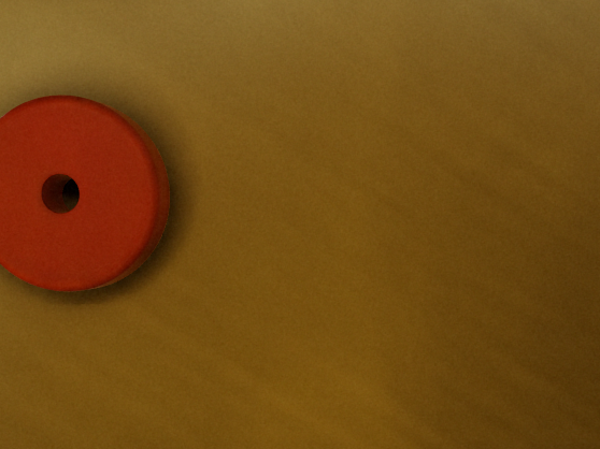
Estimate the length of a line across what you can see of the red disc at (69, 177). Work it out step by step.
True size ≈ 3.7 cm
Edge pixels: (69, 95), (69, 291)
Apparent size = 291 − 95 = 196 px
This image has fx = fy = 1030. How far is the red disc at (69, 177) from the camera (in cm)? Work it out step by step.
Depth = focal length × true size / apparent size = 1030 × 3.7 / 196 = 19.4 cm
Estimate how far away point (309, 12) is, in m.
0.199
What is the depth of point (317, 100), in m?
0.200
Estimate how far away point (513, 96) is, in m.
0.199
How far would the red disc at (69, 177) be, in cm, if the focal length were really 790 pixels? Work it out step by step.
Depth = focal length × true size / apparent size = 790 × 3.7 / 196 = 14.9 cm
